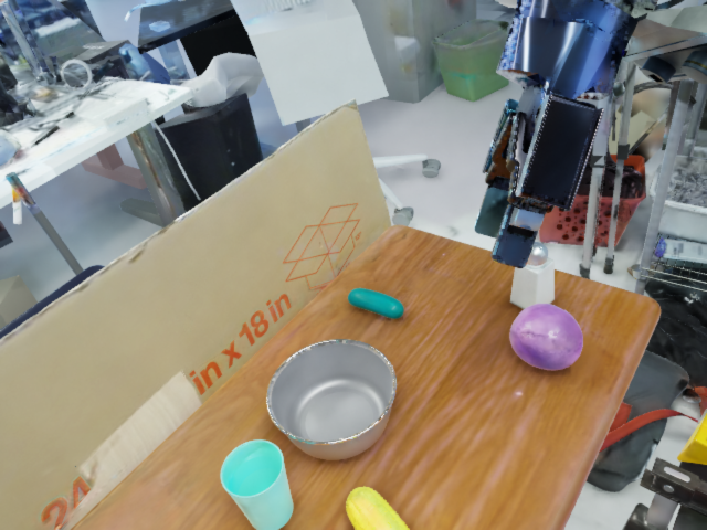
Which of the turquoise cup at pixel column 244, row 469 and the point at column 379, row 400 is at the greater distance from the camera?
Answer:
The point at column 379, row 400
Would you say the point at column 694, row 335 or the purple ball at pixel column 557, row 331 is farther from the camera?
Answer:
The point at column 694, row 335
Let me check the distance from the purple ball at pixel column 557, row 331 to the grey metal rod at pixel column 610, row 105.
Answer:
About 108.0 centimetres
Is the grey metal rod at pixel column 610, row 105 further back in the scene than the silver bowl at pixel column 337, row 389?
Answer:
Yes
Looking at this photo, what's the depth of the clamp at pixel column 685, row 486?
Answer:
About 45.6 centimetres
